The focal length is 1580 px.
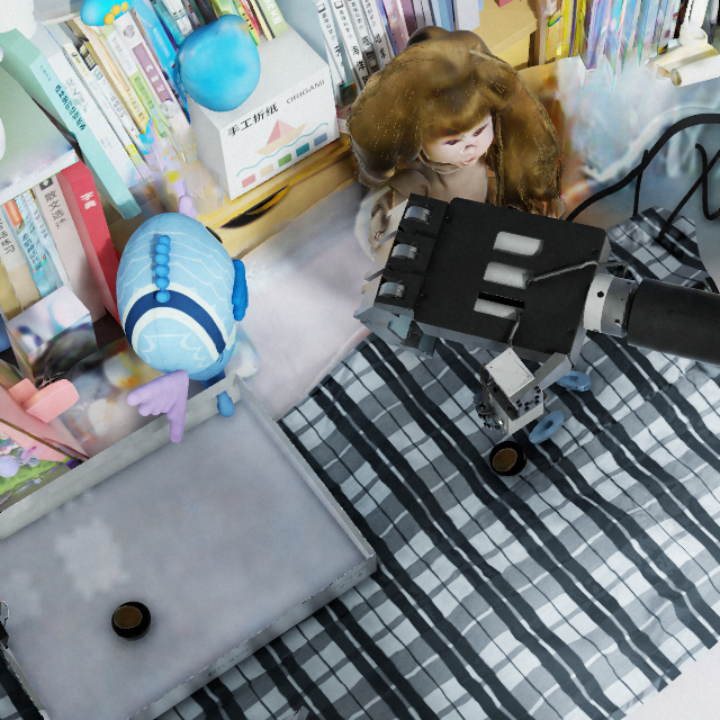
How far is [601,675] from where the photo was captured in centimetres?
128.1

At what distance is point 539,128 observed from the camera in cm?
142.1

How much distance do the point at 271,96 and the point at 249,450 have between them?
1.036 feet

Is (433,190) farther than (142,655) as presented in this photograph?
Yes

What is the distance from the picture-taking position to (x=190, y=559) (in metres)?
1.356

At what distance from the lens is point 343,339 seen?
4.835 feet

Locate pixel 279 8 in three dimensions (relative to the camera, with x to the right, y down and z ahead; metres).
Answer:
(-0.073, -0.320, 1.435)

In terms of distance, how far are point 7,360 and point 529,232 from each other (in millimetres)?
578

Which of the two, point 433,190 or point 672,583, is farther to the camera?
point 433,190

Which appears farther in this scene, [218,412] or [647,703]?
[218,412]

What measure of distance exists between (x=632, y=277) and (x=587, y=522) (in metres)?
0.251

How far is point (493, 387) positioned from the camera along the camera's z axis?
45.88 inches

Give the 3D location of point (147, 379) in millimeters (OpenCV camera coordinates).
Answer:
(-197, 18, 1460)

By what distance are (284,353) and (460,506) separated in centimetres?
22.9

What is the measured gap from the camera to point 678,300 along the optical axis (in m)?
1.107

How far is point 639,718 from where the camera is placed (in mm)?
1275

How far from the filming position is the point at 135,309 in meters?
1.307
